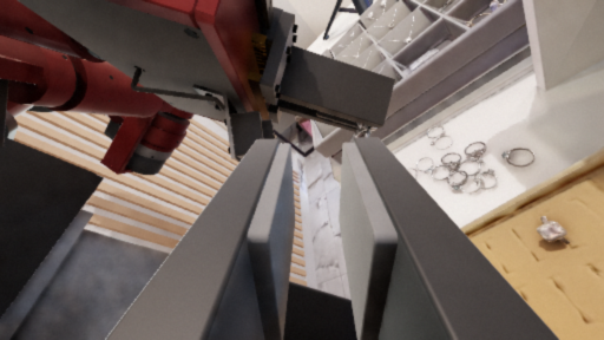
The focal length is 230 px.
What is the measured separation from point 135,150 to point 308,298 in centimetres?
43.9

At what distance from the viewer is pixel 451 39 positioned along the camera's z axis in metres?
0.29

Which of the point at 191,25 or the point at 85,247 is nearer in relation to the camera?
the point at 191,25

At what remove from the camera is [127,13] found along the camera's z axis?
0.07 m

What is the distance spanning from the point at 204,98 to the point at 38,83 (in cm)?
18.4

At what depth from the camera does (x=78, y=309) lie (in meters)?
0.25

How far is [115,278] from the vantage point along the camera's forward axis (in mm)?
286

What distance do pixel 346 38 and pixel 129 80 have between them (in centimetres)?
38.3

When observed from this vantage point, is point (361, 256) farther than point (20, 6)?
No

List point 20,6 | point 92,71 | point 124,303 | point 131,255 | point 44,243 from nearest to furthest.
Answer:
point 20,6
point 92,71
point 44,243
point 124,303
point 131,255

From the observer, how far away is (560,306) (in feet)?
0.45

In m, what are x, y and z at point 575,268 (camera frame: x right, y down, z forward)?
(0.162, 0.058, 0.137)

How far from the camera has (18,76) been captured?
17.9 centimetres

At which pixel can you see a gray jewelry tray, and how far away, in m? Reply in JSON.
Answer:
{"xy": [431, 99], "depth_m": 0.301}

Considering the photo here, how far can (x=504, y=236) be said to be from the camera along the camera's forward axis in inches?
6.70

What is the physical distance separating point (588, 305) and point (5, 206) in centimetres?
48.5

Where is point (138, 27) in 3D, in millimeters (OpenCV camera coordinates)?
(-57, -50, 81)

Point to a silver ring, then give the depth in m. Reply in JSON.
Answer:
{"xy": [546, 228], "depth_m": 0.144}

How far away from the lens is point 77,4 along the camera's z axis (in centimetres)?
7.7
